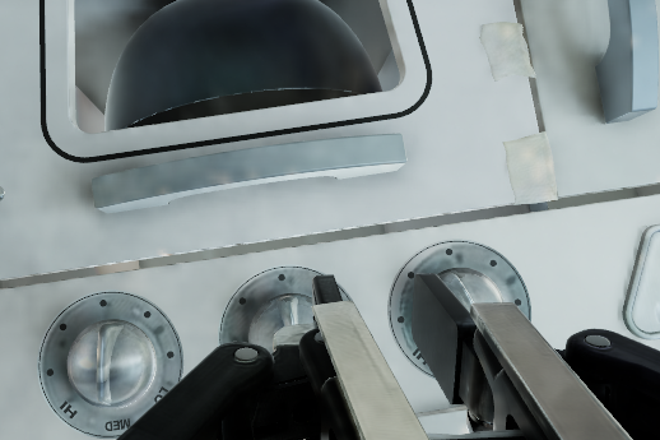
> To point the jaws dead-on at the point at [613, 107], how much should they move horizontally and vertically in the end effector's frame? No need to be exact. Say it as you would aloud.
Right five inches; up two inches.
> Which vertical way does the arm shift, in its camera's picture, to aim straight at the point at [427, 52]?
Up.
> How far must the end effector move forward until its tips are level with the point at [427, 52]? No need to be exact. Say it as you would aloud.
Four inches.
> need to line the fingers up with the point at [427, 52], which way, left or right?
Right.
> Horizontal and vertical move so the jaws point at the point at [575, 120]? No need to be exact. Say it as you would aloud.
Right four inches; up two inches.
